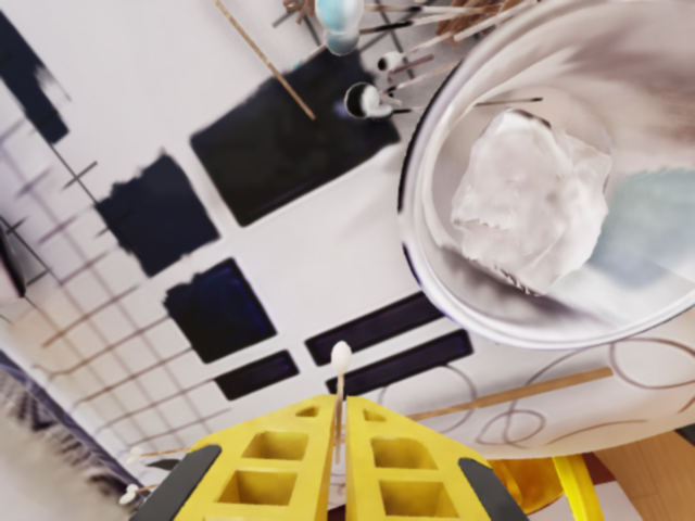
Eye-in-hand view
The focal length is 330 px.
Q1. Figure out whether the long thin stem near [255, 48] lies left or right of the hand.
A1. left

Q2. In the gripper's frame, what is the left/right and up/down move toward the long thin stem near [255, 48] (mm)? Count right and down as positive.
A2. [-28, -96]

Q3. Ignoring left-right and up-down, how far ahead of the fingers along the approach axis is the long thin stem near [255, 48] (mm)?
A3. 54

